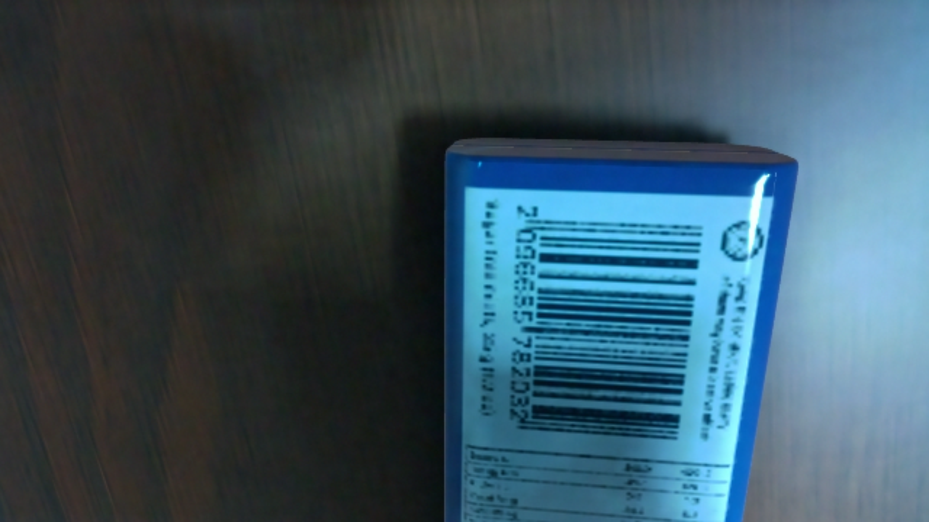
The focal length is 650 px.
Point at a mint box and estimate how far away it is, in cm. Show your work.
Position in the image: (620, 367)
Endpoints: (444, 329), (772, 329)
Apparent span = 772 − 444 = 328 px
Real span ≈ 3.8 cm
Depth = focal length × real span / apparent span = 650 × 3.8 / 328 = 7.5 cm
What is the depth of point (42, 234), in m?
0.103
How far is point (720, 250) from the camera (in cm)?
7.1
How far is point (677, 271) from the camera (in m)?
0.072
